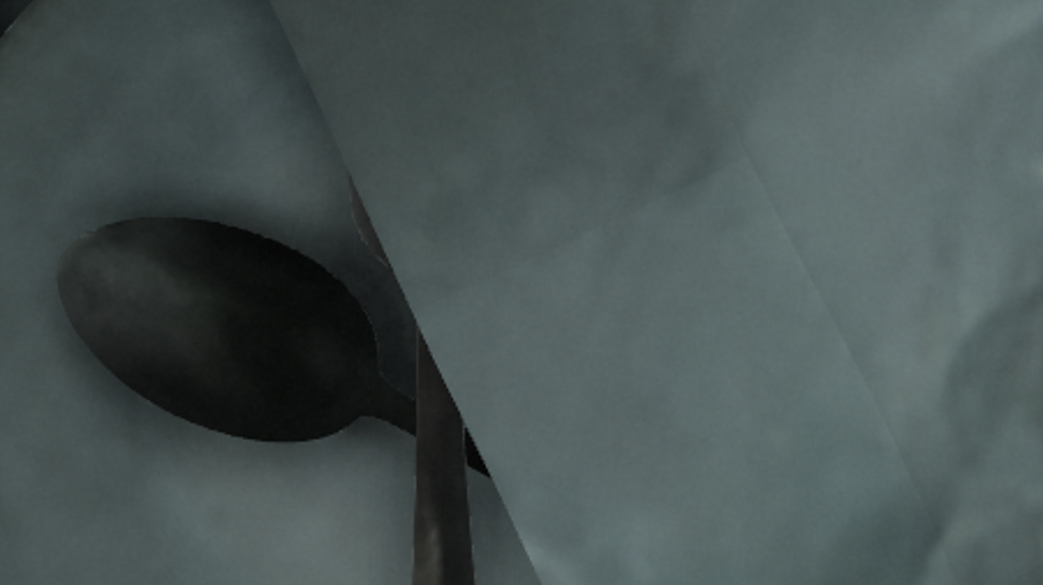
Query: The spoon — depth? Round it.
Result: 6 in
